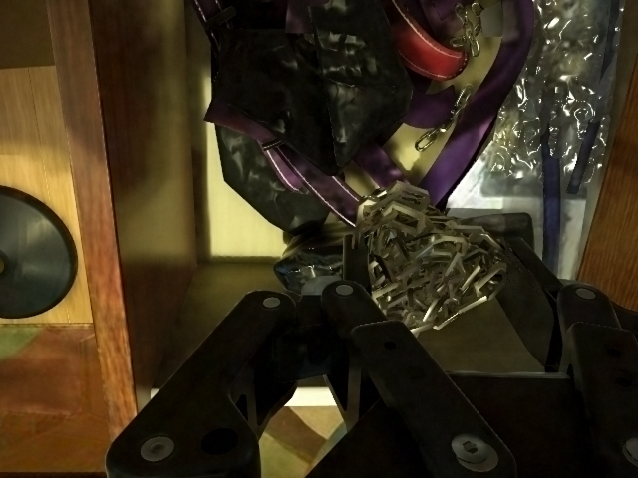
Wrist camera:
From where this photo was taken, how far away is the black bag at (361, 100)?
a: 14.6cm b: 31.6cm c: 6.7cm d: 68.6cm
b
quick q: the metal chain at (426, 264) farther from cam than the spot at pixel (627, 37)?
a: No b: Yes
a
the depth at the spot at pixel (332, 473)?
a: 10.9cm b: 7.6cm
b
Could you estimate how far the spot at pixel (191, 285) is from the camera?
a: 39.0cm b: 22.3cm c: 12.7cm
a
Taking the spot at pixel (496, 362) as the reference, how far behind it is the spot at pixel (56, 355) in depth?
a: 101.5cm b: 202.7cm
a
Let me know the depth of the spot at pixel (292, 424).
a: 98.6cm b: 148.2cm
b
